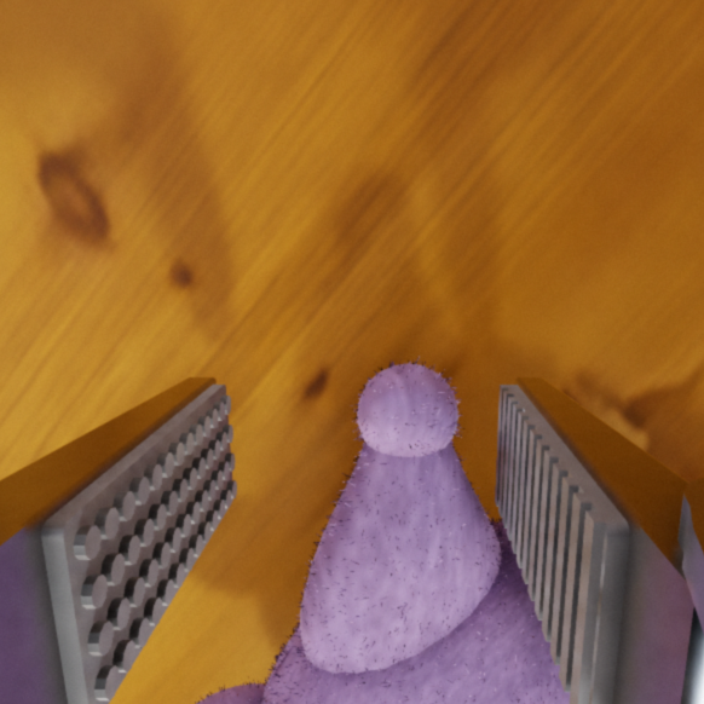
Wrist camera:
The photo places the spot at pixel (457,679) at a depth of 93 mm.
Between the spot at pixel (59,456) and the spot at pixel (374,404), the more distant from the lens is the spot at pixel (374,404).
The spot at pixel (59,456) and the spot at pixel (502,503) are 67 mm apart.
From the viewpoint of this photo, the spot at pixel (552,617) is 68 mm away.
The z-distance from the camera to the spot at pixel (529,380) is 102 mm.
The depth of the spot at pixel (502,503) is 101 mm.
